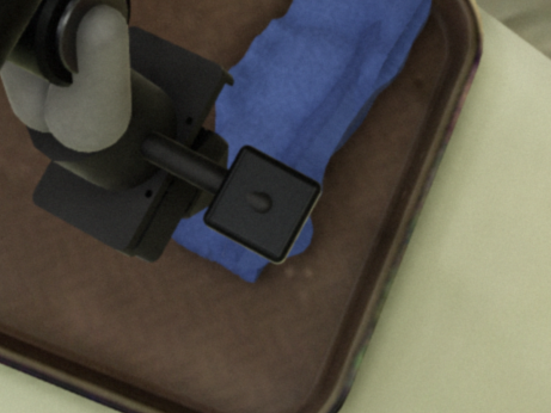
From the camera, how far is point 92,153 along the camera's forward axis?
738mm

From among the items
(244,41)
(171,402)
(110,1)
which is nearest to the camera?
(110,1)

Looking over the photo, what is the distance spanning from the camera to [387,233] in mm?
922

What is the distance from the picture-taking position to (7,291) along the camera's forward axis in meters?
0.940

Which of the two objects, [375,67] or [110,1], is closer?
[110,1]

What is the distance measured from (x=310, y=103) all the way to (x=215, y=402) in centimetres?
18.0

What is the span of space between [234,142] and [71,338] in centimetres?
14.6

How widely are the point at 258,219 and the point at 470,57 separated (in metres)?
0.257

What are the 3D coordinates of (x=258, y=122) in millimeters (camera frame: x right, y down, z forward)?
(-10, -49, 936)

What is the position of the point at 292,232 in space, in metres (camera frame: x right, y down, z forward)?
(0.008, 0.012, 0.732)

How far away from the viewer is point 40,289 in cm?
93.9

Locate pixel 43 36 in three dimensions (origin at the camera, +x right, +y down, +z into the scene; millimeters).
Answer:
(-97, -71, 674)

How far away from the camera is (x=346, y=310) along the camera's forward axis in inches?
36.25

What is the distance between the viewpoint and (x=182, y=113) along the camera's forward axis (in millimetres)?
778

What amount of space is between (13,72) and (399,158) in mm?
292

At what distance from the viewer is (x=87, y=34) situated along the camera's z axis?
679 millimetres

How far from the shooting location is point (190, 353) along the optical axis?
0.921 metres

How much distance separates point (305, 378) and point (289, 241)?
0.197 m

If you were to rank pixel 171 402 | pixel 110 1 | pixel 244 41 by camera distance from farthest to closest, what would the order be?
pixel 244 41, pixel 171 402, pixel 110 1

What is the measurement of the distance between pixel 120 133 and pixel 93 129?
16mm

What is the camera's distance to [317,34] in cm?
94.9

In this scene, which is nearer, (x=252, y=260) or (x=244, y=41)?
(x=252, y=260)
